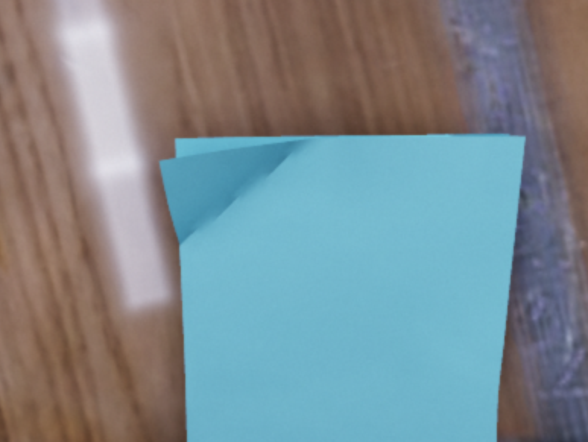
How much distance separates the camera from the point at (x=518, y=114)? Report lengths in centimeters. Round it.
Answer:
About 14 centimeters from the camera.
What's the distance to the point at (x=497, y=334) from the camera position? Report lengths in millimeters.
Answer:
I'd estimate 133 millimeters.
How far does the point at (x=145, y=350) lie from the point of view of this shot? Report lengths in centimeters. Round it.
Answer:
Looks like 14 centimeters.
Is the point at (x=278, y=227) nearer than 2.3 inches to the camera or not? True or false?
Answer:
False
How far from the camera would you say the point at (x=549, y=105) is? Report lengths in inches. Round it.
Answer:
I'd estimate 6 inches.
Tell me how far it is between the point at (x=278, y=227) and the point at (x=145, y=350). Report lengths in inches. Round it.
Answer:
Around 2 inches, point to point.
